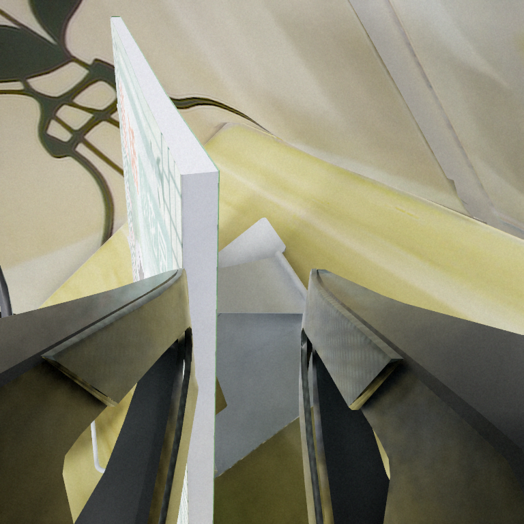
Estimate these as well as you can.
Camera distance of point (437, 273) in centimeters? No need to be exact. 37
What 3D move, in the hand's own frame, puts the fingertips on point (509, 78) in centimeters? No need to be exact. right 11, up 2, forward 16
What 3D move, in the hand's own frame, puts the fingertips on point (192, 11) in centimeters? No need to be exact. left 5, up 3, forward 38
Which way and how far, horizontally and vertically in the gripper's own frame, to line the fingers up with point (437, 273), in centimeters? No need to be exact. right 12, down 12
